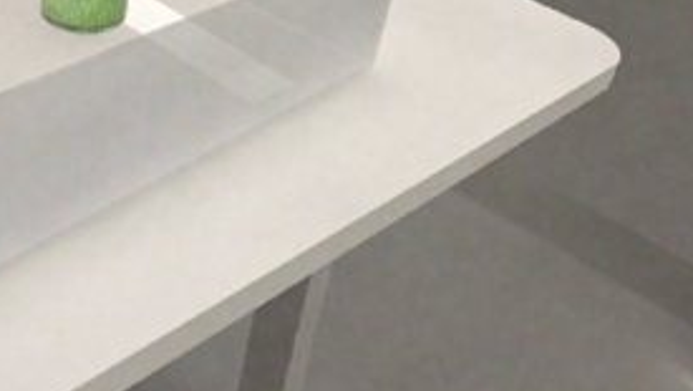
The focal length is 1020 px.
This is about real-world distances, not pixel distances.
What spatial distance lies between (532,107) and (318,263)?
21.0cm

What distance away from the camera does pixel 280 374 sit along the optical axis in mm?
912

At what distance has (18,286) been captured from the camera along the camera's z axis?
0.434m

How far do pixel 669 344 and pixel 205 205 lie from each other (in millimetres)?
1392

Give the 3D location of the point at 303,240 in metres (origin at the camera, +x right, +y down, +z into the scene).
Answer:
(-0.022, 0.022, 0.502)

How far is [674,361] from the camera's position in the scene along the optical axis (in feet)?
5.632

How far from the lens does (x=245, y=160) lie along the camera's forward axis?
54.7 cm

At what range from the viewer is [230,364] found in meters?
1.501

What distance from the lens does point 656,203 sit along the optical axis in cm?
209.2

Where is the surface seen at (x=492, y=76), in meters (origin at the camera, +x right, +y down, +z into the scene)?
(0.093, -0.077, 0.679)

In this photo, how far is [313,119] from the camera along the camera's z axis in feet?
1.949

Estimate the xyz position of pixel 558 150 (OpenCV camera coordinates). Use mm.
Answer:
(429, -95, 2187)

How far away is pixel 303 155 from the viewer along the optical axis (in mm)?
562

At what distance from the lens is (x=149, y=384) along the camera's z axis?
1434 millimetres
